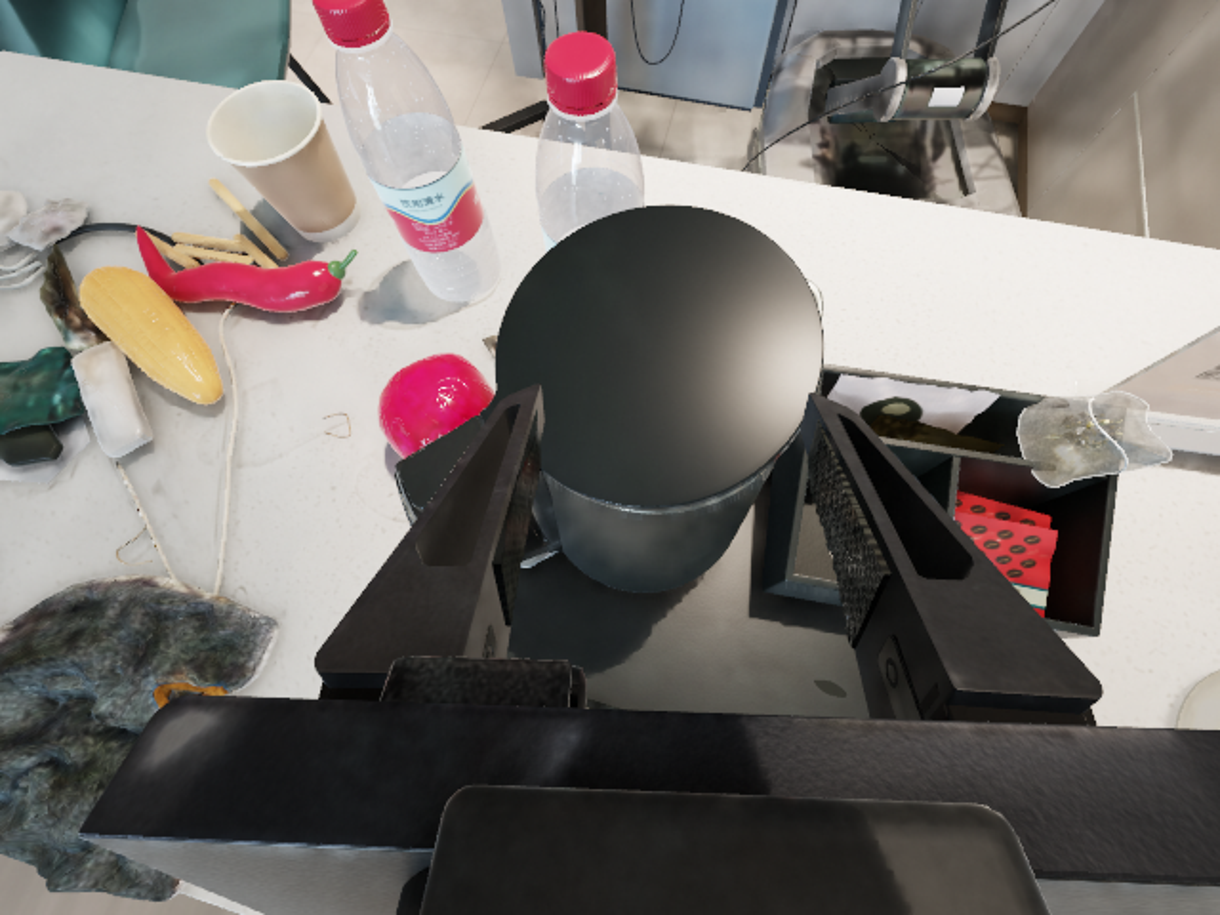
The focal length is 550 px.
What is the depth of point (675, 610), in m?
0.351
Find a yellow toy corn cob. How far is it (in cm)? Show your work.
Location: (142, 323)
Edges: (92, 270), (220, 398)
Span in the image = sqrt((220 - 92)^2 + (398 - 270)^2) = 181 px
Physical span ≈ 13.0 cm
Distance from the camera = focal length * physical span / span in the image = 550 * 13.0 / 181 = 39.5 cm
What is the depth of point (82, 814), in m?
0.301
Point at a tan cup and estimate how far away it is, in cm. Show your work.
Location: (271, 122)
Edges: (259, 194), (325, 124)
Span in the image = sqrt((325 - 259)^2 + (194 - 124)^2) = 96 px
Physical span ≈ 7.1 cm
Distance from the camera = focal length * physical span / span in the image = 550 * 7.1 / 96 = 40.7 cm
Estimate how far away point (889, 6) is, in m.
1.329
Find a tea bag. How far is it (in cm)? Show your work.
Location: (1068, 437)
Edges: (1083, 394), (1101, 476)
Span in the image = sqrt((1101 - 1083)^2 + (476 - 394)^2) = 84 px
Physical span ≈ 4.3 cm
Distance from the camera = focal length * physical span / span in the image = 550 * 4.3 / 84 = 28.2 cm
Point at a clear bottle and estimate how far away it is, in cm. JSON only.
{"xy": [406, 132], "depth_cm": 30.2}
